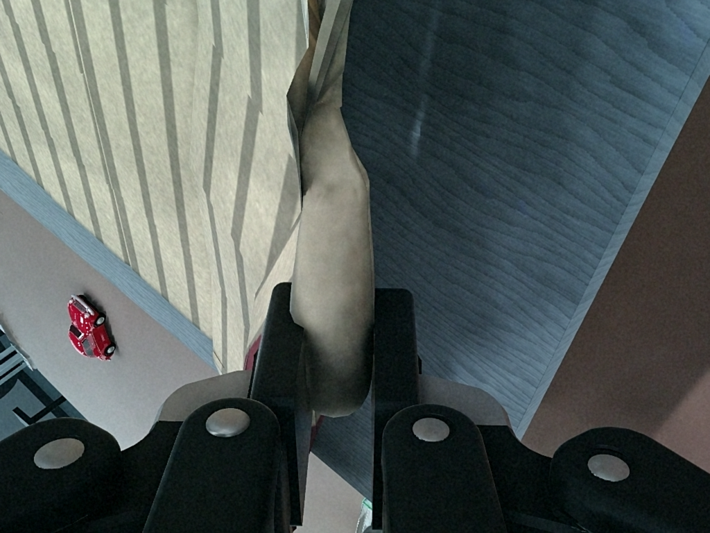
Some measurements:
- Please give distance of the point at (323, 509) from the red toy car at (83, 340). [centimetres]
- The straight-line distance between the point at (323, 509) and the red toy car at (83, 340) is 38.0 cm.
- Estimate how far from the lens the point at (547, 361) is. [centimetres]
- The estimated depth of the point at (547, 361) from the camera is 22.2 cm.
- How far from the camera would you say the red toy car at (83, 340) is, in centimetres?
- The z-distance from the camera to the red toy car at (83, 340) is 91.9 cm.
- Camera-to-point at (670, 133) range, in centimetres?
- The estimated depth of the point at (670, 133) from the camera is 15.9 cm.
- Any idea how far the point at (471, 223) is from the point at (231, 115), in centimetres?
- The point at (471, 223) and the point at (231, 115) are 8.6 cm apart.
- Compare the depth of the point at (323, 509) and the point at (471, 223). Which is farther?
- From the camera's viewpoint, the farther of the point at (323, 509) and the point at (471, 223) is the point at (323, 509).
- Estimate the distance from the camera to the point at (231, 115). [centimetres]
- The depth of the point at (231, 115) is 23.4 cm.
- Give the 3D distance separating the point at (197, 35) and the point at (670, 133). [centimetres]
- Between the point at (197, 35) and the point at (670, 133), the distance is 15.2 cm.
